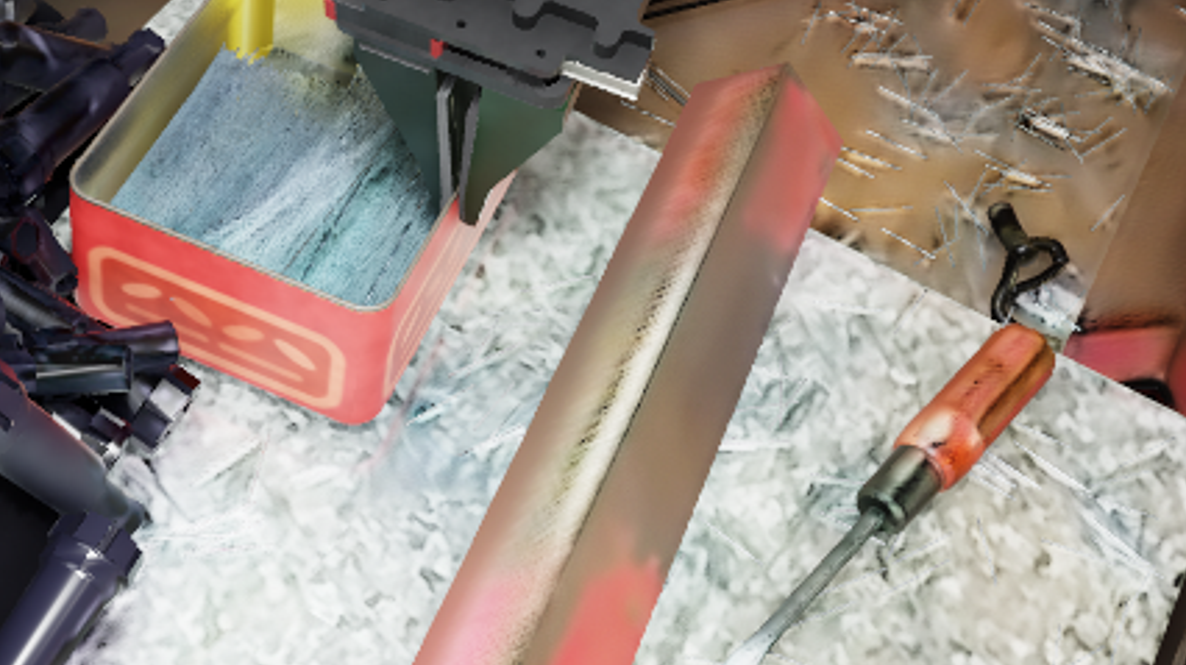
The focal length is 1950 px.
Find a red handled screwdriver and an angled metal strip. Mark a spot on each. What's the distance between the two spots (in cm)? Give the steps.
Red handled screwdriver: at (914, 466), depth ≈ 52.8 cm
Angled metal strip: at (616, 418), depth ≈ 52.3 cm
Offset in the image plane ≈ 8.3 cm
Depth offset = 52.8 - 52.3 = 0.5 cm
Straight-line distance = √(offset in the image plane² + depth offset²) = √(8.3² + 0.5²) = 8.3 cm
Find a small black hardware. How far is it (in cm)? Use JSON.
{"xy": [1011, 232], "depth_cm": 63.2}
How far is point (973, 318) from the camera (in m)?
0.588
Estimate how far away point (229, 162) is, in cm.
56.3
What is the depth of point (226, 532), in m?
0.517
